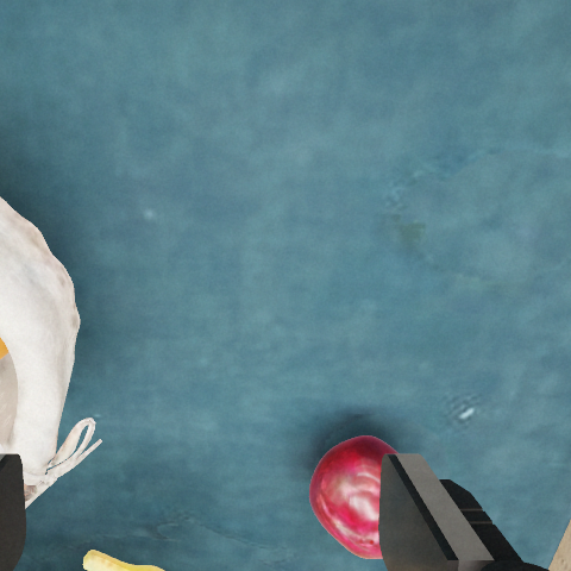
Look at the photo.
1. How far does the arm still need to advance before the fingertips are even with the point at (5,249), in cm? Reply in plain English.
About 17.8 cm along the axis.
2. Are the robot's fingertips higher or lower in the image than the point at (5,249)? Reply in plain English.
The robot's fingertips are lower in the image.
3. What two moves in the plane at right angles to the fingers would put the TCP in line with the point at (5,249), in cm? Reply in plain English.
I'd say 10.3 cm to the left and 2.9 cm up.
